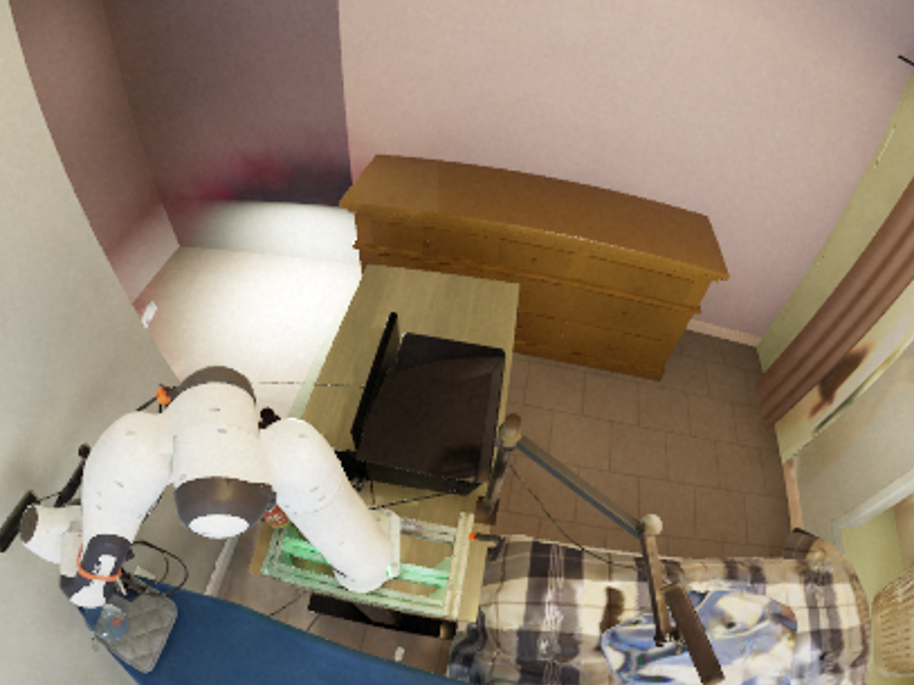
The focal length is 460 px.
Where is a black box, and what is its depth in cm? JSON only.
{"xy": [414, 409], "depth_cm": 116.0}
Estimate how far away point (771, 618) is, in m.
1.002
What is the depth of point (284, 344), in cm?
254.1
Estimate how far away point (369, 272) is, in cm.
174.2
